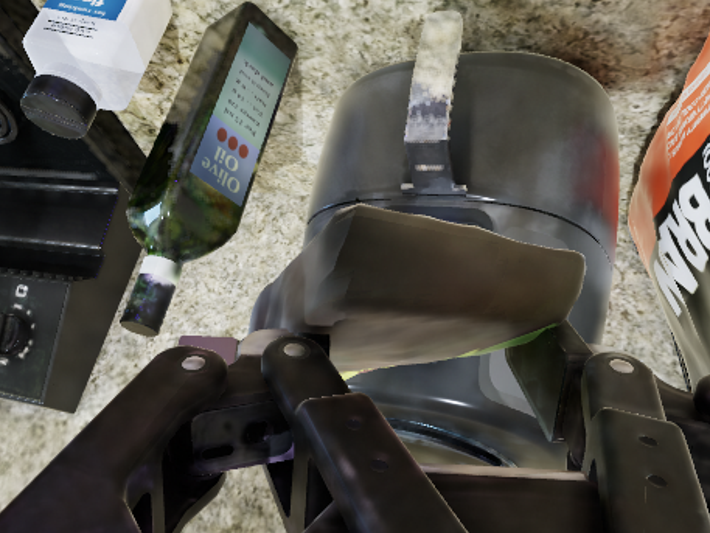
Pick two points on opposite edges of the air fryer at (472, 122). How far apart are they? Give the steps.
Actual span: about 23.3 cm
Opposite edges: (332, 115), (605, 130)
Apparent span = sqrt((605 - 332)^2 + (130 - 115)^2) = 273 px
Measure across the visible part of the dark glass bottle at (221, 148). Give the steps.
Actual span: about 9.2 cm
Opposite edges: (163, 123), (259, 165)
Apparent span = sqrt((259 - 163)^2 + (165 - 123)^2) = 105 px
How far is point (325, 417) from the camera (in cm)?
9.4
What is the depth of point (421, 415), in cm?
43.6
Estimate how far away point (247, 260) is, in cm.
82.7
